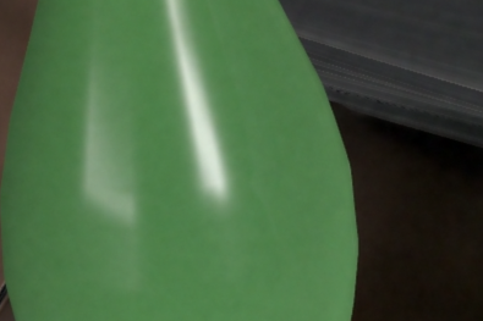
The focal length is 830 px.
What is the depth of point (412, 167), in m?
0.309
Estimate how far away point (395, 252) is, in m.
0.303
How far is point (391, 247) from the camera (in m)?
0.304
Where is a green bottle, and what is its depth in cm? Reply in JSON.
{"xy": [140, 237], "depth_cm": 13.1}
